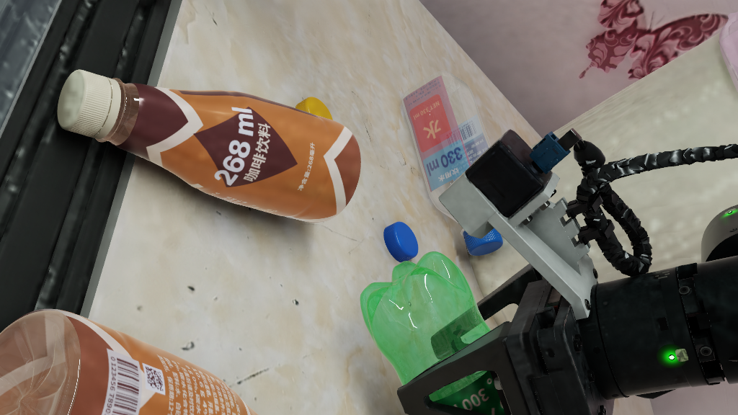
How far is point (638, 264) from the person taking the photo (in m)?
0.377

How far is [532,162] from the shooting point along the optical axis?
36.5cm

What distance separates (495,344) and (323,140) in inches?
5.63

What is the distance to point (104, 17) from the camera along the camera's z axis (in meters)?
0.409

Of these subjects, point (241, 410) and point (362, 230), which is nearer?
point (241, 410)

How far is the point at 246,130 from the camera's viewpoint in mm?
375

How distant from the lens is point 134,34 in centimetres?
43.7

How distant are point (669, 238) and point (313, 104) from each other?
276mm

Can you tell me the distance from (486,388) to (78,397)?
229mm

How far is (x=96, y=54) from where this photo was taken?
1.283 feet

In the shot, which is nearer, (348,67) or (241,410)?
(241,410)

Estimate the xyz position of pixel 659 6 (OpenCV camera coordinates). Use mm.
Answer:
(360, -250, 935)

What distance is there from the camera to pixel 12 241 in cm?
30.4

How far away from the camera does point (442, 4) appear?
0.935 metres

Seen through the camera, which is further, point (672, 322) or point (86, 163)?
point (86, 163)

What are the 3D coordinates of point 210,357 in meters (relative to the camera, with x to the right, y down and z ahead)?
(-0.076, 0.072, 0.361)
